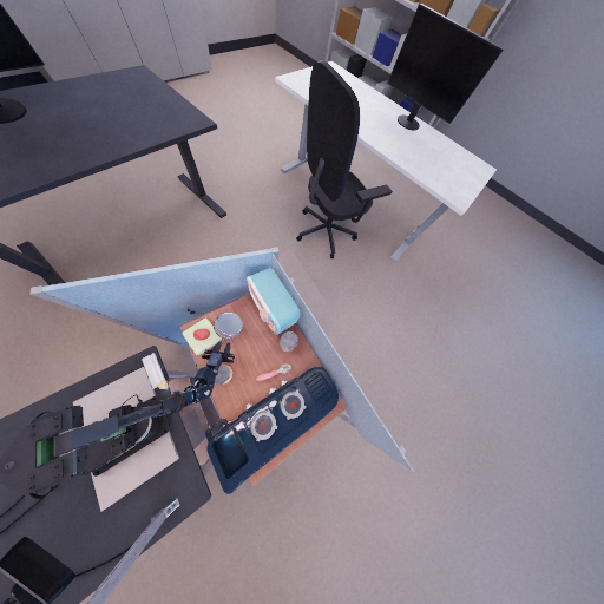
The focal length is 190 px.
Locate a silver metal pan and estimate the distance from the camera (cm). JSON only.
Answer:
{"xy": [229, 330], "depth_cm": 65.4}

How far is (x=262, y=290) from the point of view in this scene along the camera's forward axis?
669 mm

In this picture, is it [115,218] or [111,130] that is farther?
[115,218]

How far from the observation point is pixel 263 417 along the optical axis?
622mm

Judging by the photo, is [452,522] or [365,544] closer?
[365,544]

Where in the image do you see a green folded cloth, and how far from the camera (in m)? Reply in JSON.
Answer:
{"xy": [210, 341], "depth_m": 0.715}

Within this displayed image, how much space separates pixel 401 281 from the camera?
187.8 cm

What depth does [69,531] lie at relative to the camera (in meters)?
0.501

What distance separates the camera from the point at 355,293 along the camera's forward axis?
174.3 cm

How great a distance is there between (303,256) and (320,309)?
21.67 inches

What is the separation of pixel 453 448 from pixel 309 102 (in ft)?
8.184

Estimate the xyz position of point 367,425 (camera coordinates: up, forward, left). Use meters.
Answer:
(-0.422, 0.642, -0.224)

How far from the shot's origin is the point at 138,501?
1.774ft

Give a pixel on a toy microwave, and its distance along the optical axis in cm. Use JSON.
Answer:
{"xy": [269, 284], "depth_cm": 68.2}

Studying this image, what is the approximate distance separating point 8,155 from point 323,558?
2.609 meters

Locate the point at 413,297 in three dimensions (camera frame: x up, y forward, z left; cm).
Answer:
(4.0, 182.8, -108.7)

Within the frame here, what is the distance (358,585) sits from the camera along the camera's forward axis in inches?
41.39

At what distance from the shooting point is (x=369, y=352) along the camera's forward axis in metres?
1.557

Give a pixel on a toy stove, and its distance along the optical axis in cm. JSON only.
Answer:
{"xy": [228, 457], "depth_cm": 59.4}

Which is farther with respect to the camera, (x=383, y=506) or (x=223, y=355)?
(x=383, y=506)

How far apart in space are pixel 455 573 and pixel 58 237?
11.850ft
